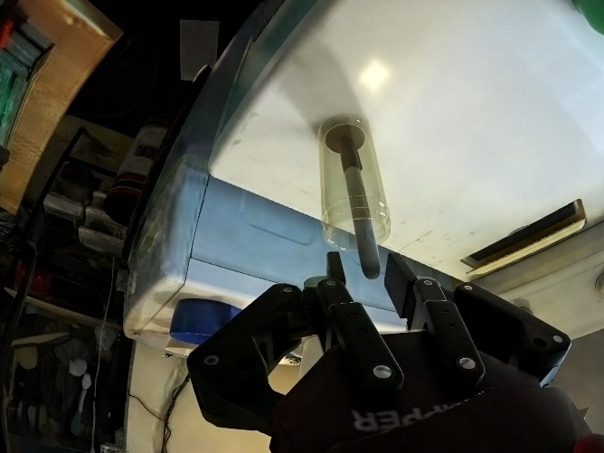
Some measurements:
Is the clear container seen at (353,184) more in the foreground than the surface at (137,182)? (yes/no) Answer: Yes
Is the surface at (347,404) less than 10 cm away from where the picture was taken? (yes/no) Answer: Yes
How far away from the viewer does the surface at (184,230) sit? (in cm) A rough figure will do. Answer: 35 cm
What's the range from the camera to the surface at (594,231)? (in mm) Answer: 334 mm
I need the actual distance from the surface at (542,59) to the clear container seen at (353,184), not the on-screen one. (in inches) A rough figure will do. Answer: 7 in
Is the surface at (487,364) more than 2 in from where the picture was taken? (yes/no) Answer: Yes
